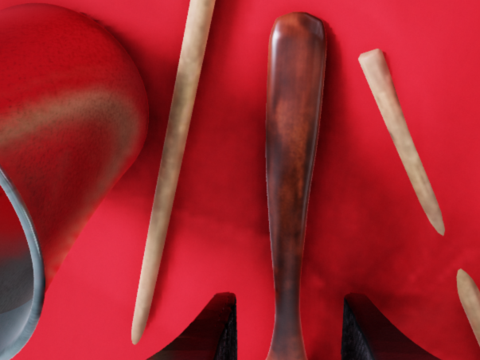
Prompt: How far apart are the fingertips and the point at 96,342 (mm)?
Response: 80

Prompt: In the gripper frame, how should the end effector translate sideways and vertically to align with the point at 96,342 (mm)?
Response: 70 left, 25 down

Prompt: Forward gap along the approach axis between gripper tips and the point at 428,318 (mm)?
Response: 5

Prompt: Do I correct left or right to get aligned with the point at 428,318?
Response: right

